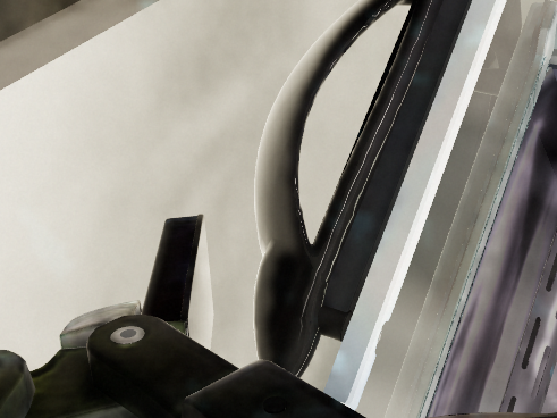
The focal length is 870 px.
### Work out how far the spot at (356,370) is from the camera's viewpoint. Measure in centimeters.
18.3

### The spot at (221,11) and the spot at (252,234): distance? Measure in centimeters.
7.3

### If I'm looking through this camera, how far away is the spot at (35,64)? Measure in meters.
0.200

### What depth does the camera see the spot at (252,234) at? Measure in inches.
11.1

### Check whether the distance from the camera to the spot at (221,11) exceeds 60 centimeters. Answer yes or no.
no

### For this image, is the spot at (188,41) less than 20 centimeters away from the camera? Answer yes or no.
no

